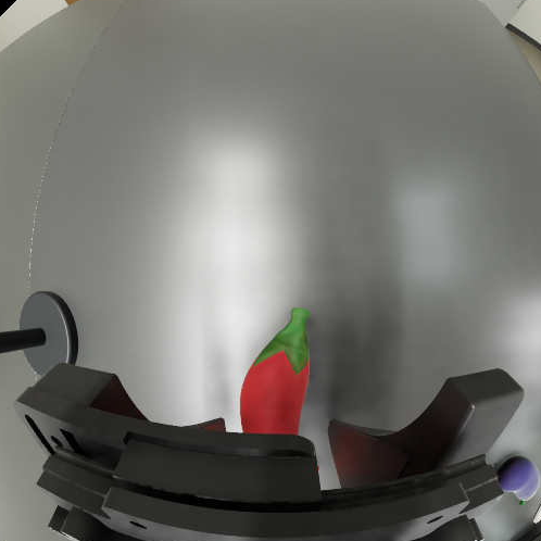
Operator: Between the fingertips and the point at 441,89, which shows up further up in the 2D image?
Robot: In the 2D image, the point at 441,89 appears further up.
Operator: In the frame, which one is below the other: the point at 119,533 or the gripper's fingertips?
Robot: In the frame, the point at 119,533 is below the gripper's fingertips.
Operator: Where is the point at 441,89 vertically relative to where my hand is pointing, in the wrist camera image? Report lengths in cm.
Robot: Approximately 23.7 centimeters up.
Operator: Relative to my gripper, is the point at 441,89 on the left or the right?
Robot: Right, no doubt.
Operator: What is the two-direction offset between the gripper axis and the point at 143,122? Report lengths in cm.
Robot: It's 10.3 centimeters left and 19.0 centimeters up in the gripper's frame.
